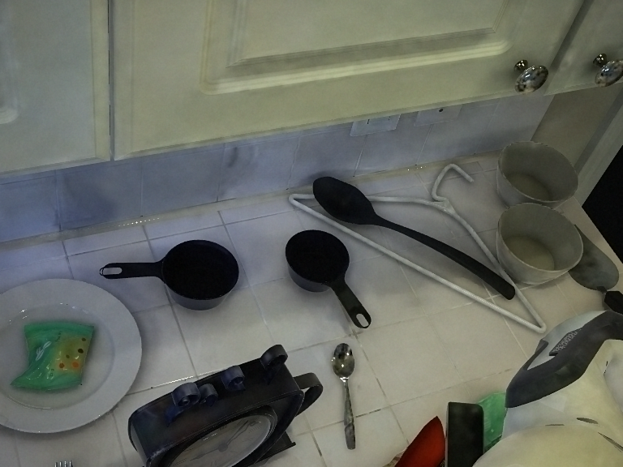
| distance from camera to the green packet near x=43, y=372 | 0.994 m |
| distance from camera to the black boxy appliance near x=251, y=398 | 0.835 m |
| distance from camera to the metal spoon near x=344, y=365 | 1.092 m |
| distance from camera to the black measuring cup near x=196, y=274 | 1.142 m |
| distance from camera to the white hanger near x=448, y=209 | 1.291 m |
| distance from camera to the black serving spoon near x=356, y=207 | 1.259 m |
